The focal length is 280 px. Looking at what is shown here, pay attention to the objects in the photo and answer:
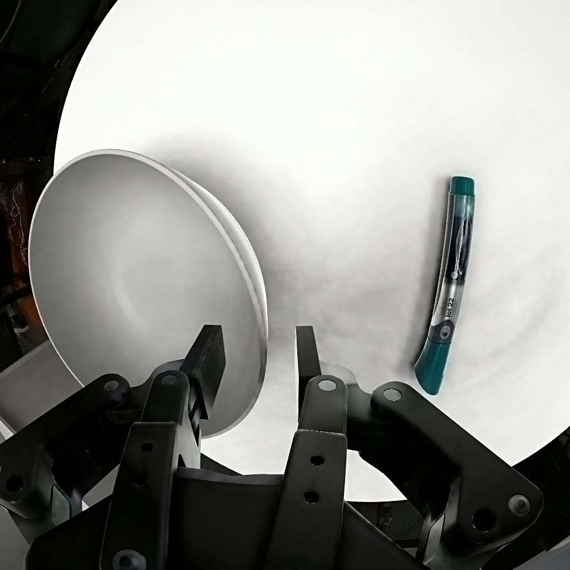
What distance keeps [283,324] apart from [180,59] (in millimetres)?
193

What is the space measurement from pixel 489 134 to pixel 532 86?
0.187 feet

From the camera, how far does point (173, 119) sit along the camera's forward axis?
0.489ft

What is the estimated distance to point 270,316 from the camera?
0.600 ft

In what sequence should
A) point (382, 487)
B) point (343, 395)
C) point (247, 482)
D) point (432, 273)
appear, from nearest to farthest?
point (247, 482), point (343, 395), point (432, 273), point (382, 487)

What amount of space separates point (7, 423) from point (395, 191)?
1.386 metres

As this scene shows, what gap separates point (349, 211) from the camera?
15.0 cm

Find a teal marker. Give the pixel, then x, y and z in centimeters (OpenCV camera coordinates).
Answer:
[451, 299], at (9.3, 0.8, 13.7)

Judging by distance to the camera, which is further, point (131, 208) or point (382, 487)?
point (382, 487)

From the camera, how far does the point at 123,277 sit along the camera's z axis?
0.630ft

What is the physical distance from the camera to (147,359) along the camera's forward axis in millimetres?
197

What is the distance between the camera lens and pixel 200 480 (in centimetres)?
4.8

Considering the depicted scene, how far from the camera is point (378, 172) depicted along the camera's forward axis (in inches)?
5.47

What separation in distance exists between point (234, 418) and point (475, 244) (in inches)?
6.65

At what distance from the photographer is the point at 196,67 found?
134 millimetres

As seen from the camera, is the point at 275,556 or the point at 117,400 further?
the point at 117,400

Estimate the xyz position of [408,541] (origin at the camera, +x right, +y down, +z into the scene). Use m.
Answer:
(0.201, 0.417, 0.287)

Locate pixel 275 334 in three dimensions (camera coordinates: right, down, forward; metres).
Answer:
(-0.006, 0.033, 0.187)
